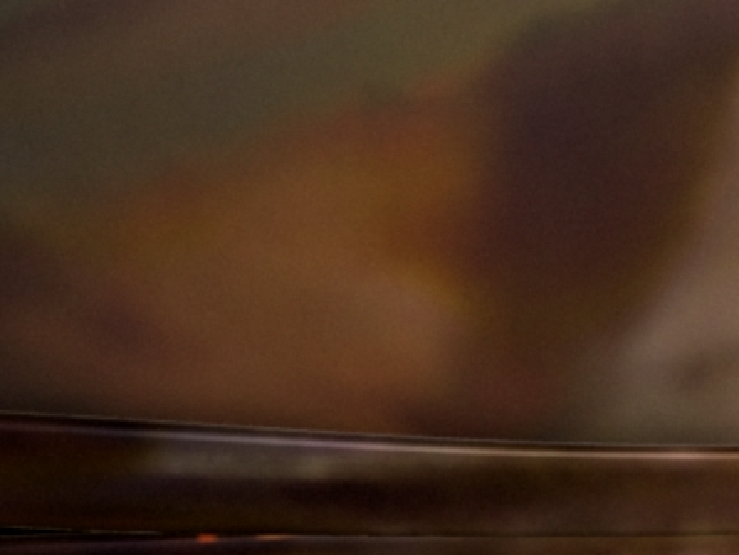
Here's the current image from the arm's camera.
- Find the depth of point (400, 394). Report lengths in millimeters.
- 128 millimeters
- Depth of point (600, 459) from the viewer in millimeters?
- 124 millimeters
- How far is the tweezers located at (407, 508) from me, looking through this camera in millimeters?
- 125 millimeters
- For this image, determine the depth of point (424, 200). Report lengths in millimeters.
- 126 millimeters
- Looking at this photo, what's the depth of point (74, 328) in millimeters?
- 128 millimeters
